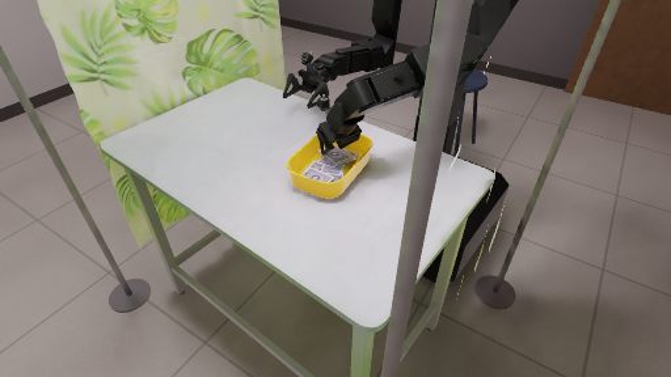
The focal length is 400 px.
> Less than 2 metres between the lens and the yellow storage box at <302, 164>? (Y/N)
Y
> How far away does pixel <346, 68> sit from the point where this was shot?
1.35 metres
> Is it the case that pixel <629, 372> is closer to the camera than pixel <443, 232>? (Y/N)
N
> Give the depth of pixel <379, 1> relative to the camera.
1.36 metres
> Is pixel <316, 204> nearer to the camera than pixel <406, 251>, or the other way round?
pixel <406, 251>
